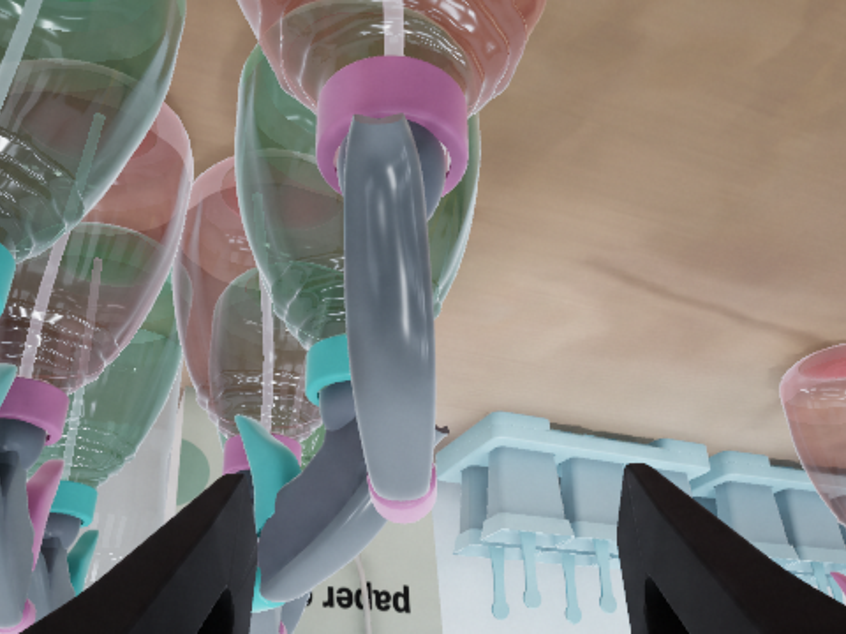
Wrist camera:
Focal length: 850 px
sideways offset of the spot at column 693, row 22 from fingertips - 9.7 centimeters right
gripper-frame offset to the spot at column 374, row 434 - 1.1 centimeters left, 1.4 centimeters down, 3.4 centimeters forward
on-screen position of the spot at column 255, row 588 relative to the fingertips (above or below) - below
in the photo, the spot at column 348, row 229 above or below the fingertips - above
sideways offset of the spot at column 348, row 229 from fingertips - 1.3 centimeters left
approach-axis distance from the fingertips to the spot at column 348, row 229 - 3.3 centimeters
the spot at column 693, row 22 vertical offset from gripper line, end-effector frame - 1.7 centimeters up
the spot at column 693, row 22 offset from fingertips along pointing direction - 23.3 centimeters
